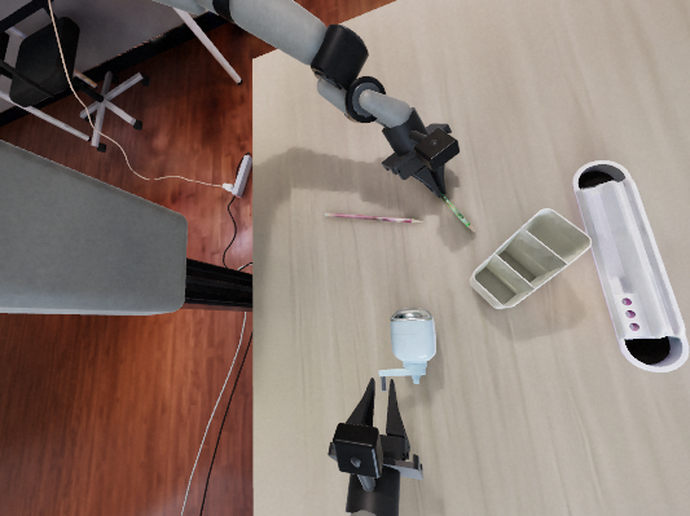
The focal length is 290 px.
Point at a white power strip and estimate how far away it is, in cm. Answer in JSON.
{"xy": [238, 192], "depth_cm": 158.6}
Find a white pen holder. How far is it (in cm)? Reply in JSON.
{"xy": [522, 270], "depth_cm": 44.5}
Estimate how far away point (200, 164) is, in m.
1.785
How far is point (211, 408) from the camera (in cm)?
143.3
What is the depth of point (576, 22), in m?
0.493
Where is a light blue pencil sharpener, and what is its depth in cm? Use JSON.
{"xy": [411, 351], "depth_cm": 39.3}
